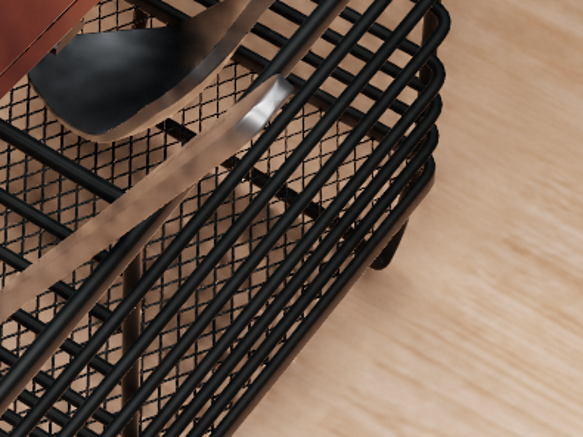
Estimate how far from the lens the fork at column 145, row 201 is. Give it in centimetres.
68.7 centimetres
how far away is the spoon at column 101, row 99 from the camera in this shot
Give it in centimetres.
85.0 centimetres
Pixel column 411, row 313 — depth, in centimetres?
86.8 centimetres
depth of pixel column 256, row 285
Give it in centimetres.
83.2 centimetres
